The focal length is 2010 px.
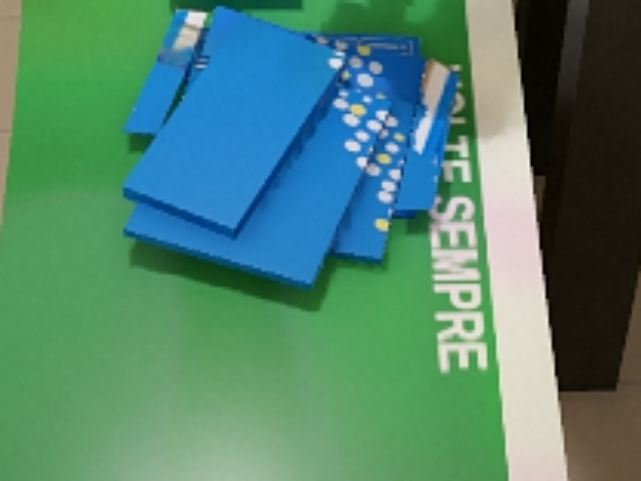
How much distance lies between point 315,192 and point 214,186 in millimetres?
121

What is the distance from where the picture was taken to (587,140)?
2.90 metres

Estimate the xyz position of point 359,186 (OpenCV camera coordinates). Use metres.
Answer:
(0.046, -0.064, 2.395)

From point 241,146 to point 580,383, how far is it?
3.892 ft

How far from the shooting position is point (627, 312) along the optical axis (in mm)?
3225

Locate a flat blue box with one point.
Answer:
(328, 171)

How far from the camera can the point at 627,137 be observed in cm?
289.5

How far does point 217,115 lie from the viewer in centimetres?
240.5

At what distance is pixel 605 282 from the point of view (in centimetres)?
316.1

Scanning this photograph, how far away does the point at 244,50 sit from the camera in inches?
97.23

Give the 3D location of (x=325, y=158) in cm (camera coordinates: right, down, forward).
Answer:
(0.6, -9.7, 239.9)

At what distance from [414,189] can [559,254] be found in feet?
2.56

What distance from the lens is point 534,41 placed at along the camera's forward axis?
3423 mm

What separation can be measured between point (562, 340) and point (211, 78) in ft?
3.46

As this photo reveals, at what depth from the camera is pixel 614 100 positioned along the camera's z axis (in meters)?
2.83
